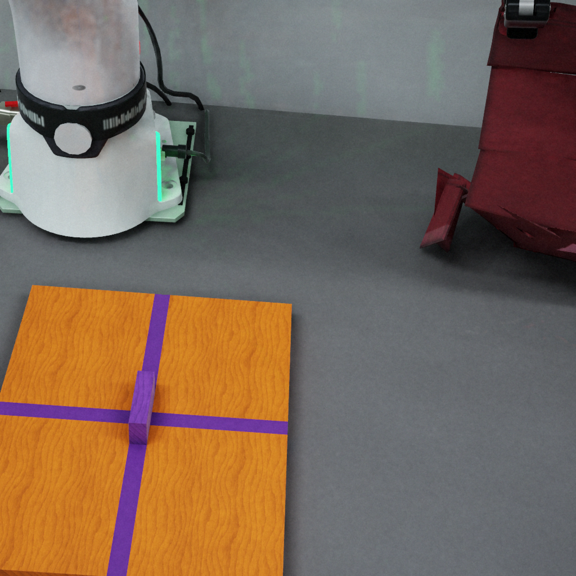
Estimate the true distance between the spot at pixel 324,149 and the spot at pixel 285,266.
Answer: 21 cm.
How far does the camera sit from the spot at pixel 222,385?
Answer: 93 cm.
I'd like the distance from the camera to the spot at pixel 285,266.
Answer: 108 cm.
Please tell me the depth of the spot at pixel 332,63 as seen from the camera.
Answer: 126 cm.
